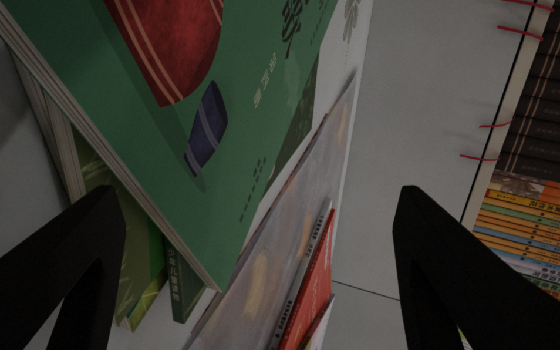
* **viewer distance to the patterned table mat near (295, 217):** 42.1 cm
* **proximity winner the dark green book near (188, 287) vs the point at (499, 43):** the dark green book near (188, 287)
* **the point at (195, 336) distance from lens:** 25.3 cm
* **camera depth of the point at (441, 240):** 7.6 cm
* **the point at (367, 332) distance to camera:** 87.7 cm
* **the point at (546, 53) z distance from camera:** 55.4 cm
* **depth to the point at (552, 224):** 69.3 cm
* **line length the patterned table mat near (295, 217) to the dark green book near (188, 287):** 24.7 cm
